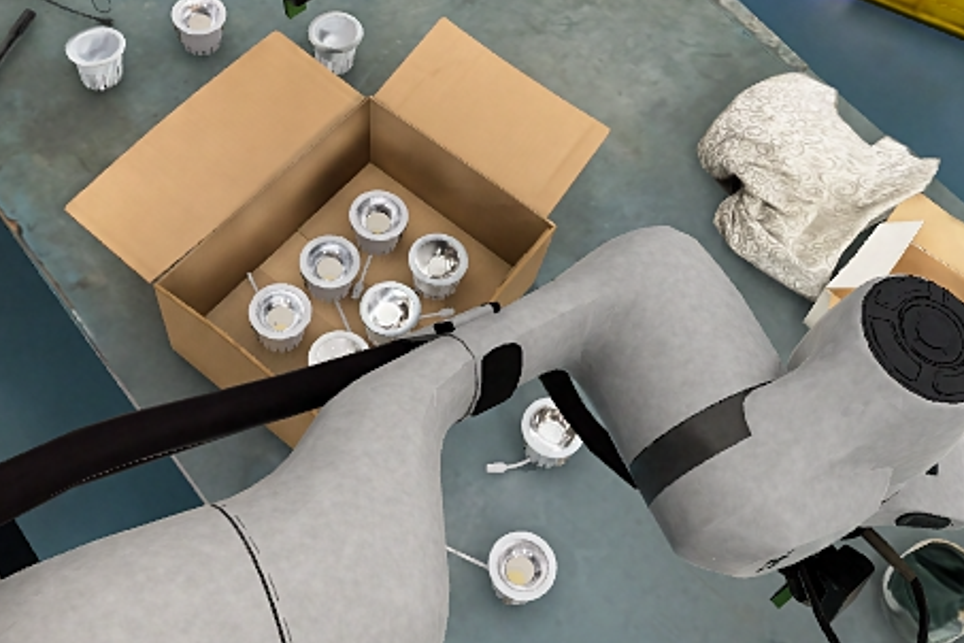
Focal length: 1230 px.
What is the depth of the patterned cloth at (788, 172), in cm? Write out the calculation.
True size ≈ 22.1 cm
Opposite edges: (712, 122), (870, 227)
Size in pixels = sqrt((870 - 712)^2 + (227 - 122)^2) = 190 px
Depth = focal length * true size / size in pixels = 1230 * 22.1 / 190 = 143.1 cm
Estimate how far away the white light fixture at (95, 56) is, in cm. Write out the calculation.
True size ≈ 7.6 cm
Opposite edges: (95, 25), (95, 88)
Size in pixels = 88 - 25 = 63 px
Depth = focal length * true size / size in pixels = 1230 * 7.6 / 63 = 148.4 cm
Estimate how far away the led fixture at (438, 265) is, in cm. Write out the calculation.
True size ≈ 7.0 cm
Opposite edges: (438, 234), (438, 297)
Size in pixels = 297 - 234 = 63 px
Depth = focal length * true size / size in pixels = 1230 * 7.0 / 63 = 136.7 cm
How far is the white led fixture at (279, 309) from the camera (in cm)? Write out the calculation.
True size ≈ 7.4 cm
Opposite edges: (278, 283), (281, 353)
Size in pixels = sqrt((281 - 278)^2 + (353 - 283)^2) = 70 px
Depth = focal length * true size / size in pixels = 1230 * 7.4 / 70 = 130.0 cm
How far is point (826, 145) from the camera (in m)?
1.480
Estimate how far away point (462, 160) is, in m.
1.327
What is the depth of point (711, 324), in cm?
60.6
